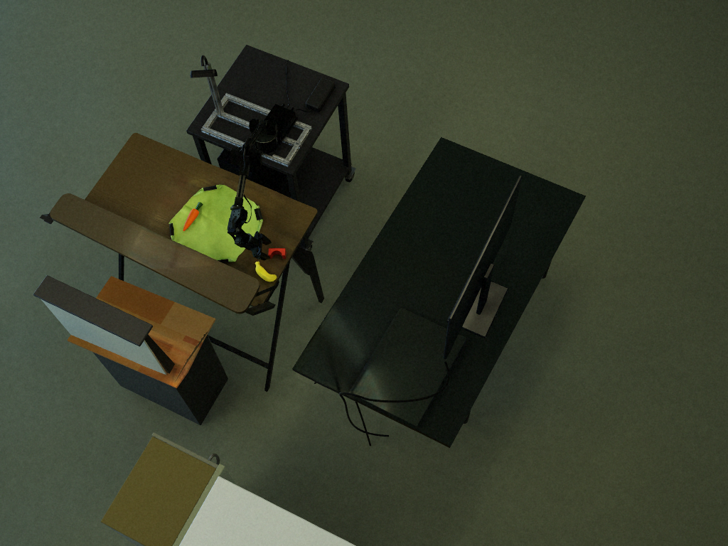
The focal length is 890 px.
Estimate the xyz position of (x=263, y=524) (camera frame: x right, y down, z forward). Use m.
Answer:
(-0.293, 0.733, 2.605)

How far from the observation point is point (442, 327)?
309.9 centimetres

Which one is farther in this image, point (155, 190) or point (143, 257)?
point (155, 190)

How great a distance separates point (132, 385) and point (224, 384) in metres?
0.371

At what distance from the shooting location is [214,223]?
324.4 centimetres

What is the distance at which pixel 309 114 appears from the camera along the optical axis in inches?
136.47

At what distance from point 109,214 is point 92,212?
65mm

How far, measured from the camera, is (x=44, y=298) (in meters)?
2.862

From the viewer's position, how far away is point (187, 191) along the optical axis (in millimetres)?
3311

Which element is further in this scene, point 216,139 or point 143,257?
point 216,139

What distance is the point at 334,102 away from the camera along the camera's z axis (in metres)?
3.490

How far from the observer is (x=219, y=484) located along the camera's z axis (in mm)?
2661

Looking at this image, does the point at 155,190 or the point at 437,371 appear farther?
the point at 155,190

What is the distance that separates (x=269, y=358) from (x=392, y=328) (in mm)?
702

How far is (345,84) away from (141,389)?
1.460m

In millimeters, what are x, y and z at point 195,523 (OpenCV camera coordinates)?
(-492, 733, 2612)

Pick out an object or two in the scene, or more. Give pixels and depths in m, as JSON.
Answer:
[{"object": "power supply brick", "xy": [324, 94], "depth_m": 3.463}]

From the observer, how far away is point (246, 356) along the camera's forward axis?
365.8cm
